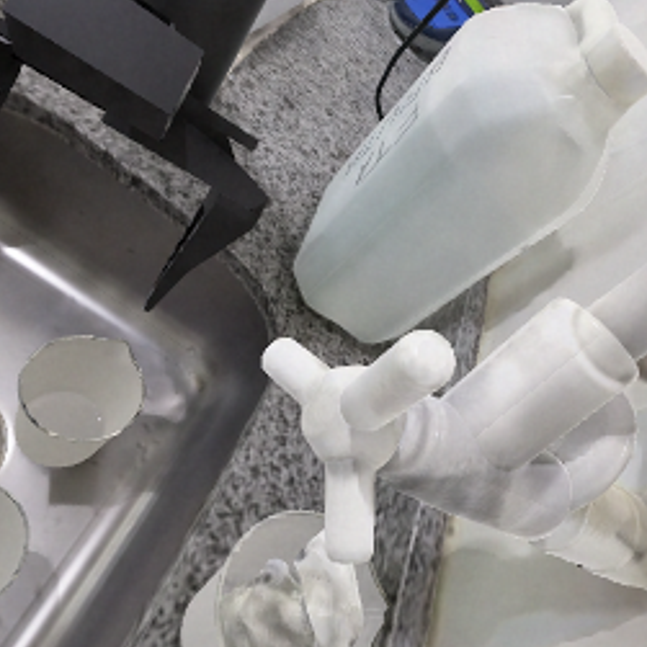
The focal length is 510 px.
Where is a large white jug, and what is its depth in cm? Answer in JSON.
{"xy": [537, 135], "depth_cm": 29.8}
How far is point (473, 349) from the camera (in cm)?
39.6
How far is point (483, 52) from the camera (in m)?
0.326
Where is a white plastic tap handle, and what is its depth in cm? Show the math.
Pixel: (354, 439)
Edges: (359, 366), (370, 559)
Span in pixels = √((370 - 359)² + (559 - 366)²) = 193 px
Physical span ≈ 4.1 cm
Distance = focal length × physical span / span in pixels = 510 × 4.1 / 193 = 10.8 cm
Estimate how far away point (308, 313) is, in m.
0.441
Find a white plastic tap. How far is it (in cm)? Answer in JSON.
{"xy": [565, 442], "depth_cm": 15.1}
